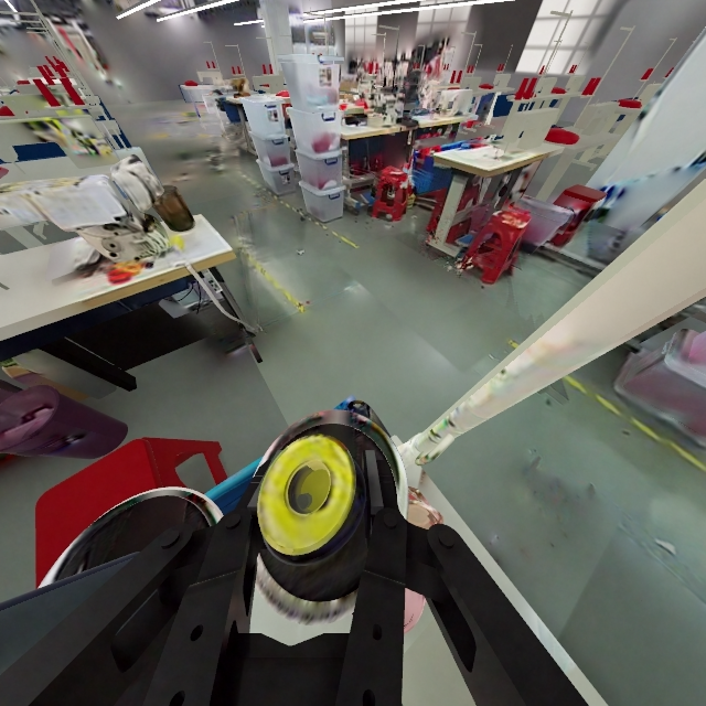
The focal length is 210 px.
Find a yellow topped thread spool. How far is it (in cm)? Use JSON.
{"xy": [290, 541], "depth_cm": 6.6}
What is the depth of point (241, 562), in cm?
6.6
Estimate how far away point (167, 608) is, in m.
0.070
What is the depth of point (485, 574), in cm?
6.3
